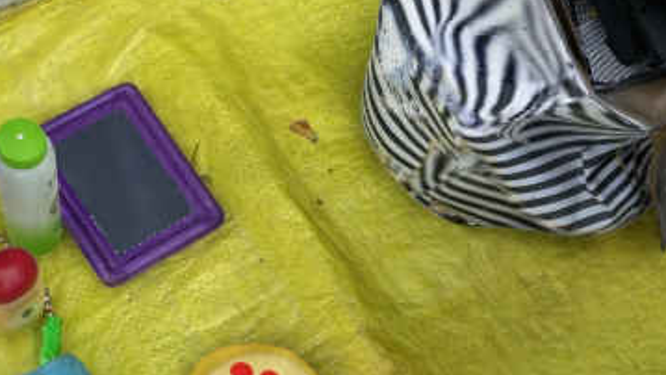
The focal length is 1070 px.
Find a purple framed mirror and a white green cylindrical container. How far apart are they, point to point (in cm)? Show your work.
Purple framed mirror: at (125, 229), depth ≈ 67.8 cm
White green cylindrical container: at (34, 190), depth ≈ 58.0 cm
Difference in the image plane ≈ 3.7 cm
Depth difference = 67.8 − 58.0 = 9.8 cm
Straight-line distance = √(difference in the image plane² + depth difference²) = √(3.7² + 9.8²) = 10.5 cm
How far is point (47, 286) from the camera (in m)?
0.670
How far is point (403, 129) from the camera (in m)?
0.670
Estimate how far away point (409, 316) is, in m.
0.695
